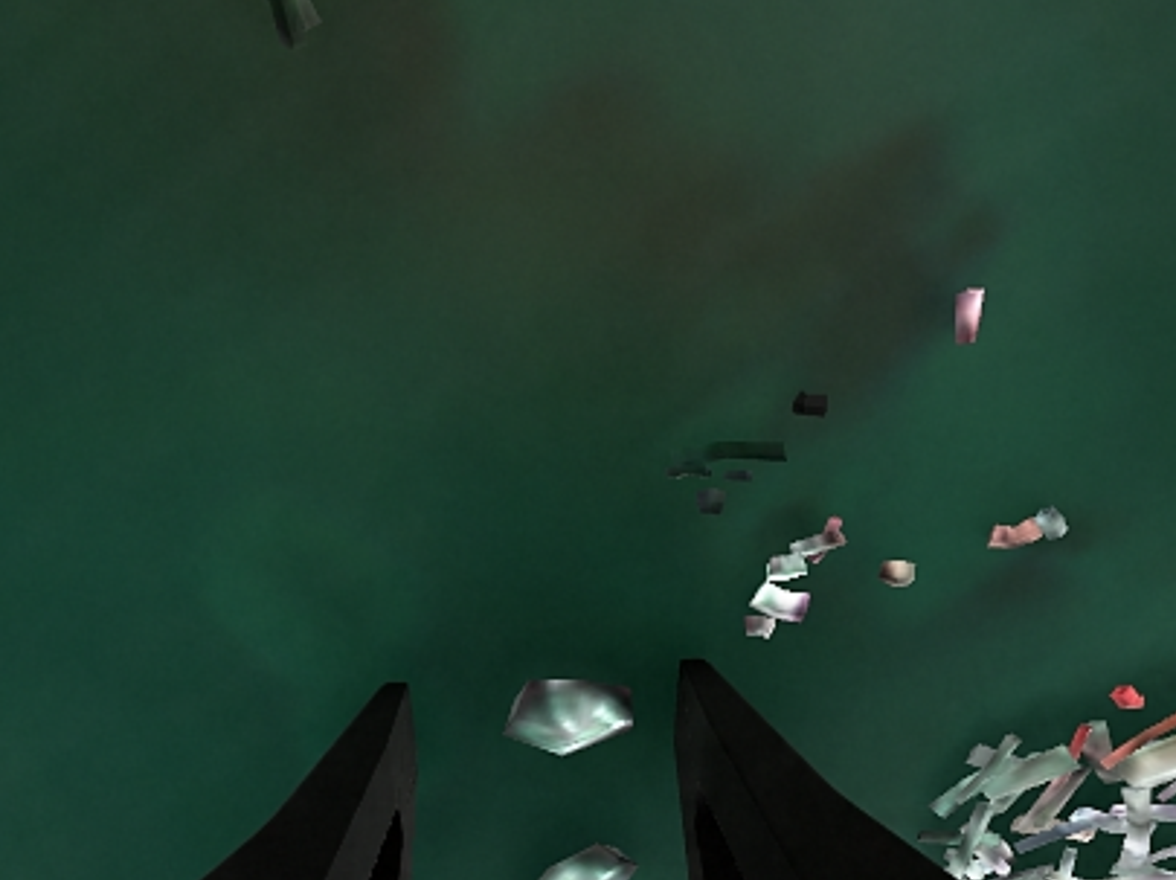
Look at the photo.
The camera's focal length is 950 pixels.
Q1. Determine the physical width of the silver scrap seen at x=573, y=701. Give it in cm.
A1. 1.5cm

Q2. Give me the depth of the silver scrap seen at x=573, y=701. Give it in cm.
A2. 11.2cm

